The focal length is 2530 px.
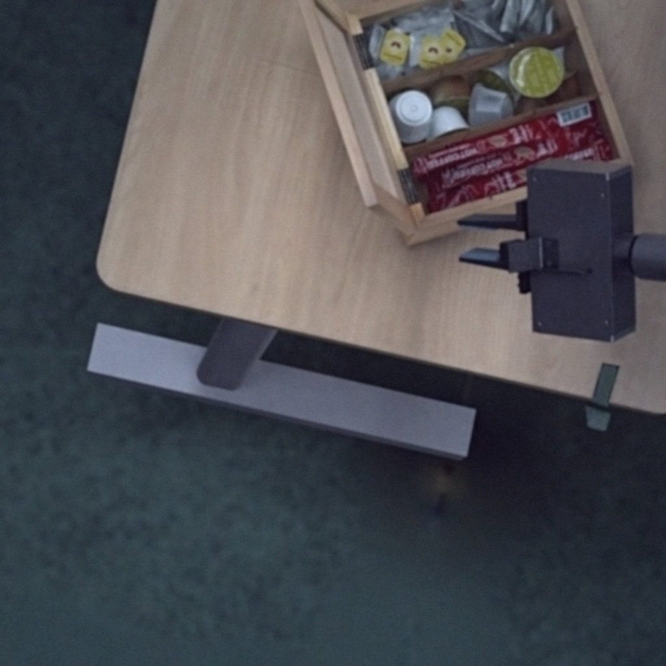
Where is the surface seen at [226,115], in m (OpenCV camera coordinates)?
(-0.107, -0.217, 2.522)

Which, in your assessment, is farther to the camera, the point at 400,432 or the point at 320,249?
the point at 400,432

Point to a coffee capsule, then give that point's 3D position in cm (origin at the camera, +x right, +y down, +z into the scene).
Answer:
[525, 70], at (19.0, -25.9, 249.9)

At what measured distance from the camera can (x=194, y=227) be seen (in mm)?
2497

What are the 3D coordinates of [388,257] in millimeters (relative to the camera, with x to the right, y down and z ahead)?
(55, -75, 2519)

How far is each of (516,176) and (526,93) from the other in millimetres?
84

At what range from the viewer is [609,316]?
221.4cm

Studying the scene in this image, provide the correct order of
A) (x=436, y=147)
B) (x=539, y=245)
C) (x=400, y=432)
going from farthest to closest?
(x=400, y=432) → (x=436, y=147) → (x=539, y=245)

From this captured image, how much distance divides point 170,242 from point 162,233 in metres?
0.011

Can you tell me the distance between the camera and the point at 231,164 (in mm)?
2513

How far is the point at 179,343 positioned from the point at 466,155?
0.737m

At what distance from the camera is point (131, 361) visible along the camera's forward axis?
309.7 cm

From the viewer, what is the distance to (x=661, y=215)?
2566 mm

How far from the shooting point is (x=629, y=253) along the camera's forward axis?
7.202ft

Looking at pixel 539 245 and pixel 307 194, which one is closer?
pixel 539 245

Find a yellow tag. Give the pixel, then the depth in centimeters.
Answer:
(391,54), 250.6 centimeters

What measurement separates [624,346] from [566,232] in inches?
13.55

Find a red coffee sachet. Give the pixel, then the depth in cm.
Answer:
(442, 157), 246.8 cm

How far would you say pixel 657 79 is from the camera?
259.1 centimetres

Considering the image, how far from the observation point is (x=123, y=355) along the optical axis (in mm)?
3097
